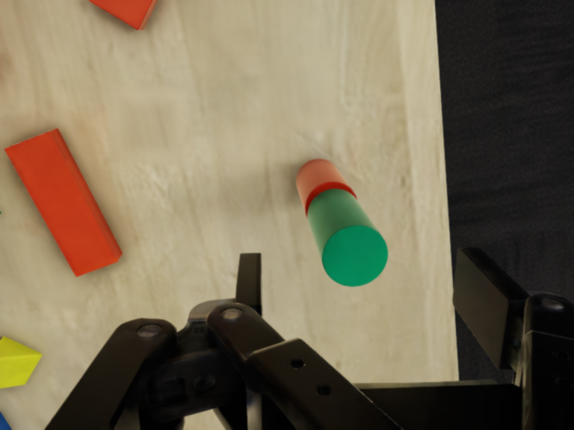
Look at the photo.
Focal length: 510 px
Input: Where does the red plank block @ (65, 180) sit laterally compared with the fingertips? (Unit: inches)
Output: left: 6.0
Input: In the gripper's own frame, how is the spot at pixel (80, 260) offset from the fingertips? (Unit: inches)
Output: left: 5.9, down: 2.3 and forward: 5.8
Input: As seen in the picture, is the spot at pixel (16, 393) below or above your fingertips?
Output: below
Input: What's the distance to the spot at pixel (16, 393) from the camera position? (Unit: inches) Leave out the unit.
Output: 14.6
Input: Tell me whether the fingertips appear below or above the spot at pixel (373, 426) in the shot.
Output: above
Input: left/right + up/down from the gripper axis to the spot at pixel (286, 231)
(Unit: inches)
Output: left: 0.6 and down: 1.9
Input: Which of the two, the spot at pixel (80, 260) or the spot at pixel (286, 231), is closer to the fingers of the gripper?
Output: spot at pixel (286, 231)
